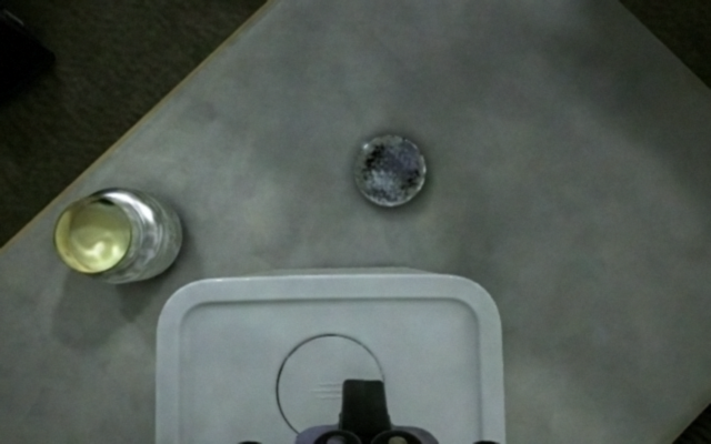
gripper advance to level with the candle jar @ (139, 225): 15.0 cm
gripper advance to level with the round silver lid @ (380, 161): 19.1 cm
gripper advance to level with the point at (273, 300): 4.1 cm
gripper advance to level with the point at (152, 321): 20.1 cm
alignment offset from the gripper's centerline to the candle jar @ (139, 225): left: 17.0 cm, up: 6.6 cm
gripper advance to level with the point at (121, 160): 20.4 cm
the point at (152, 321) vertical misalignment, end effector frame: down: 2.0 cm
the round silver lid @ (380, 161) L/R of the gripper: right
